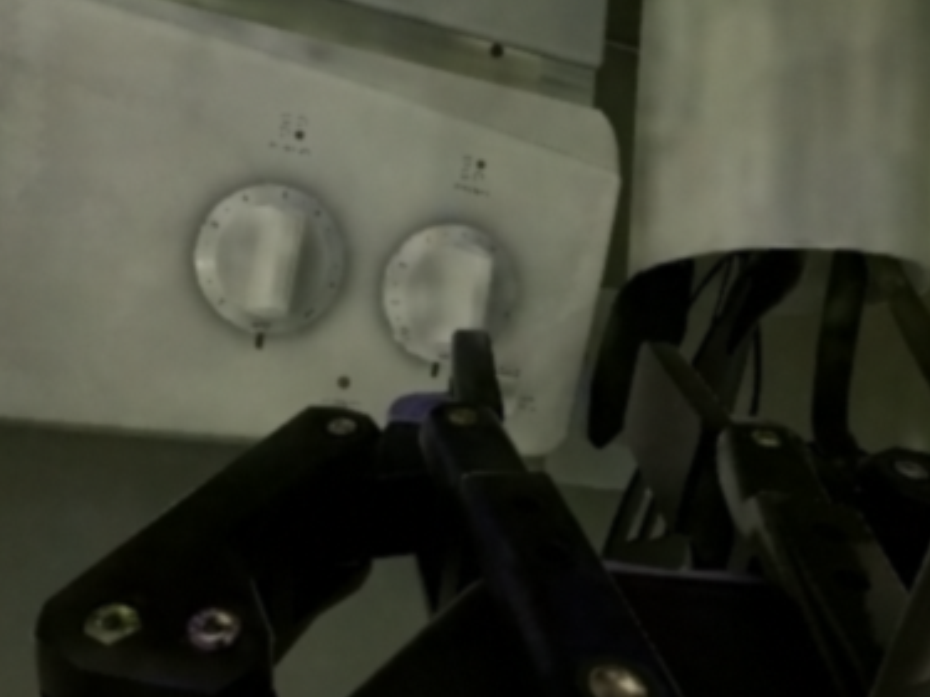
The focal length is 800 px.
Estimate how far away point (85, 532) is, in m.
0.372
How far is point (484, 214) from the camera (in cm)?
32.4
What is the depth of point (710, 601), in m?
0.090
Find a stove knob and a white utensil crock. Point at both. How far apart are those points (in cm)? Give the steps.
Stove knob: pixel (452, 276), depth ≈ 30.3 cm
White utensil crock: pixel (787, 90), depth ≈ 30.6 cm
Offset across the image ≈ 14.7 cm
Depth offset = 30.6 - 30.3 = 0.3 cm
Total distance = √(offset across the image² + depth offset²) = √(14.7² + 0.3²) = 14.7 cm
